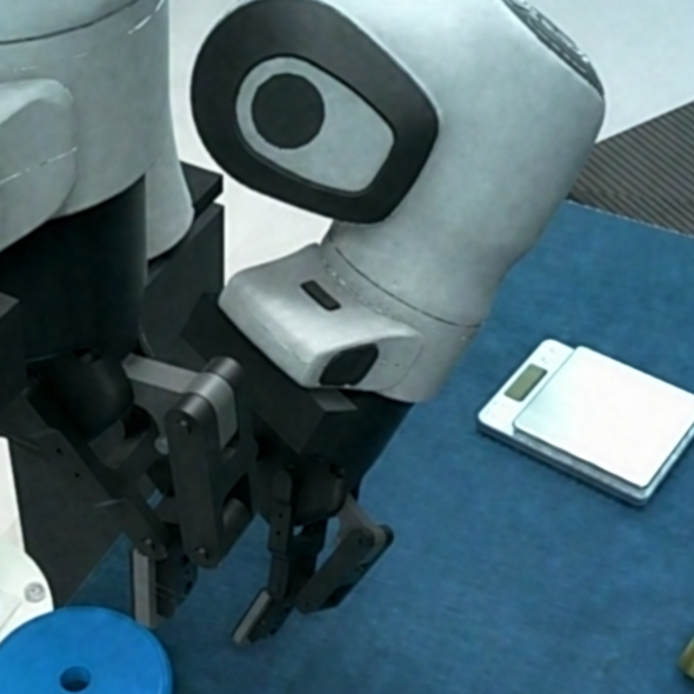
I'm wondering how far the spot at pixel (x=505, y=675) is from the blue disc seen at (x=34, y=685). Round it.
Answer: 27 cm.
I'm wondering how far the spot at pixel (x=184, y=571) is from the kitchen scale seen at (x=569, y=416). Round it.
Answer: 55 cm.
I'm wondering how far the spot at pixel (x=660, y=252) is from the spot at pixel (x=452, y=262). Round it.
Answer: 50 cm.
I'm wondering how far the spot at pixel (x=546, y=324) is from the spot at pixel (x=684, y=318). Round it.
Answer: 10 cm.
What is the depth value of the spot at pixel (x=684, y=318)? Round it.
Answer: 104 cm.
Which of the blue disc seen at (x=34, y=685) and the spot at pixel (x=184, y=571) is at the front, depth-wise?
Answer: The spot at pixel (x=184, y=571).
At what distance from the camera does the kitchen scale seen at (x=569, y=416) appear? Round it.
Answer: 93 cm.
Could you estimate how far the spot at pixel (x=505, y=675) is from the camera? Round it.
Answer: 79 cm.
